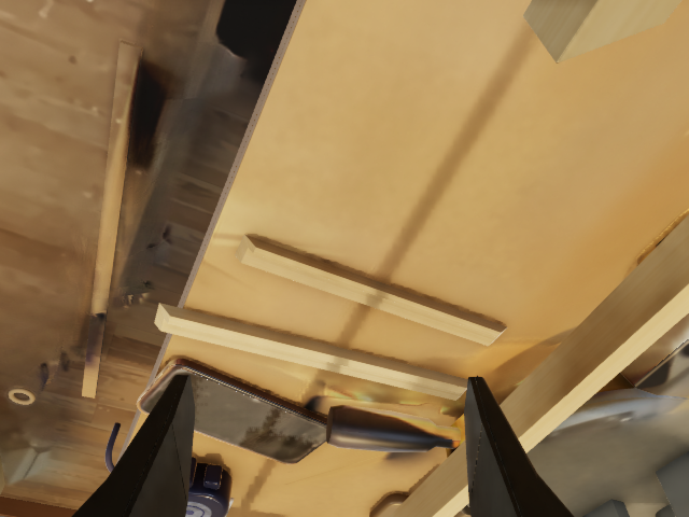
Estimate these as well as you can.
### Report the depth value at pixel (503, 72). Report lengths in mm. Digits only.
299

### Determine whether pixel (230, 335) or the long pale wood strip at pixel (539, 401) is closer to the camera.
long pale wood strip at pixel (539, 401)

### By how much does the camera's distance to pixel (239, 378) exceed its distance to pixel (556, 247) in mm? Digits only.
90

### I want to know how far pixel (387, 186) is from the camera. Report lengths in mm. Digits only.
346

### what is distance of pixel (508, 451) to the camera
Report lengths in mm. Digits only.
100

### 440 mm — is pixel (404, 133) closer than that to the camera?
Yes.

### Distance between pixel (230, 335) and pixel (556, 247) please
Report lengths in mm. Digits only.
246

